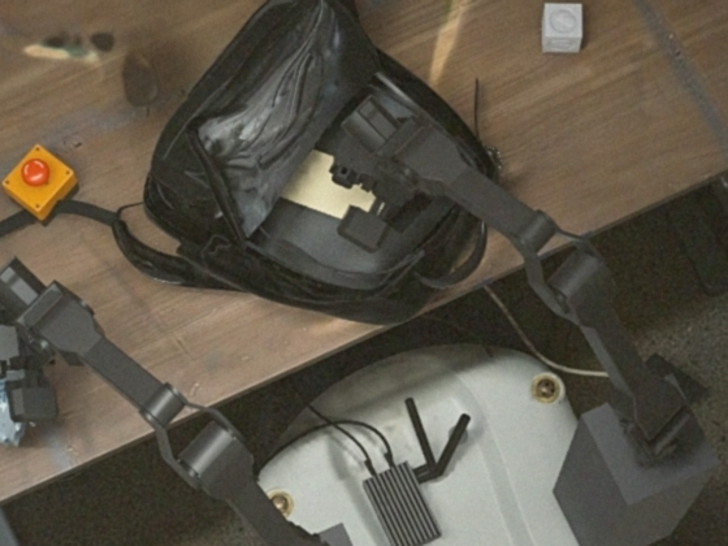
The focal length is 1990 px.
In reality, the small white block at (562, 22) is 0.06 m wide.
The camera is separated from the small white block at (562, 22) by 2.85 m.
